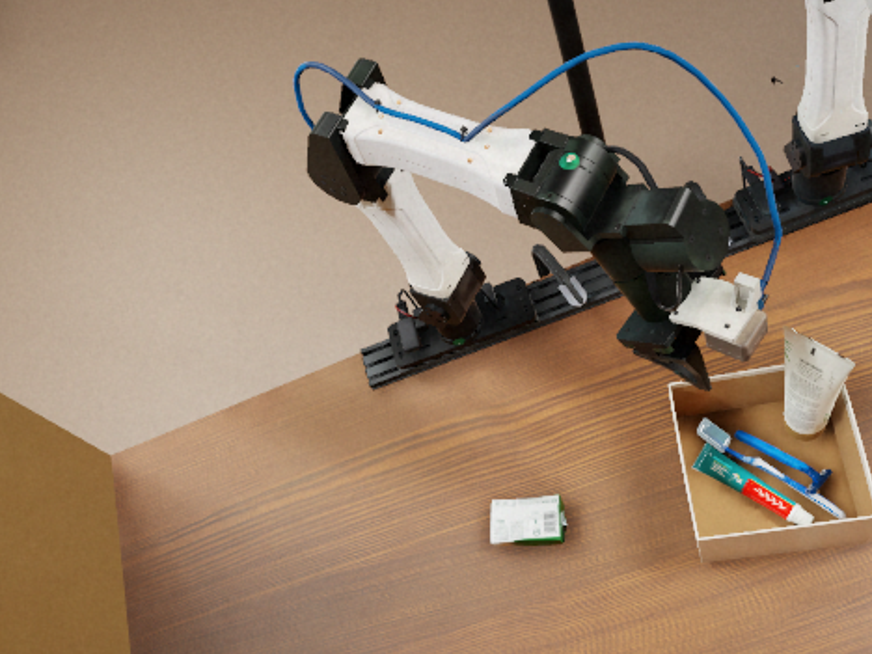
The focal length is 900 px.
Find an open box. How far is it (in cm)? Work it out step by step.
Location: (725, 531)
Endpoints: (760, 369), (791, 551)
Span in the image = sqrt((791 - 760)^2 + (551 - 369)^2) = 185 px
Actual span: about 20.3 cm
Depth = focal length * actual span / span in the image = 900 * 20.3 / 185 = 98.8 cm
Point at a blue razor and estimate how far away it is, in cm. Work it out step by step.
Location: (815, 474)
Endpoints: (746, 432), (823, 483)
Span in the image = sqrt((823 - 746)^2 + (483 - 432)^2) = 92 px
Actual span: about 10.2 cm
Depth = focal length * actual span / span in the image = 900 * 10.2 / 92 = 99.8 cm
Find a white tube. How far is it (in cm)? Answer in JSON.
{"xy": [815, 371], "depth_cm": 92.4}
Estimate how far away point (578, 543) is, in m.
1.08
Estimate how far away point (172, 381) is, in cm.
229.5
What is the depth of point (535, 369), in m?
1.20
